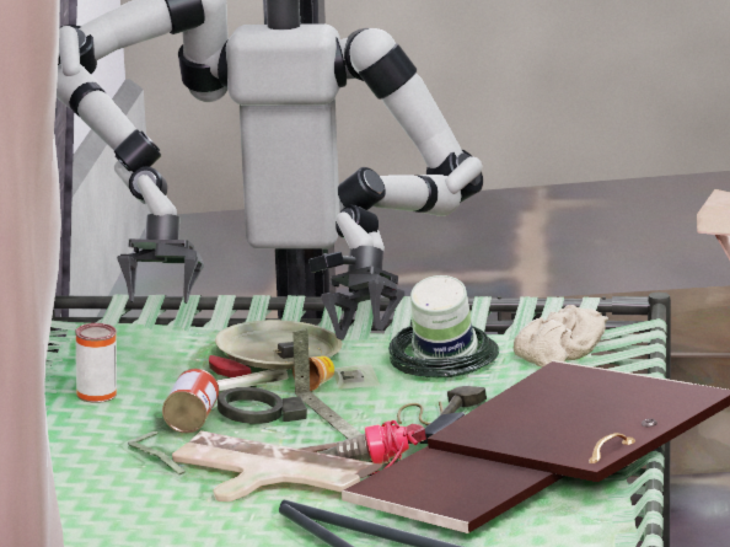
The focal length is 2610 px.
Input: Not the pixel distance, the real one: how far is the point at x=425, y=128 from the dark grey pipe @ x=285, y=513? Measure in meters. Roughly is fine.
Output: 0.9
Input: Tell me the distance between the camera and the wide scraper @ x=312, y=468. Measure in meters. Roughly is fine.
Output: 4.1
Input: How far from the camera would you say the dark grey pipe @ x=285, y=513 is? Measure in meters. Roughly is fine.
Output: 3.9
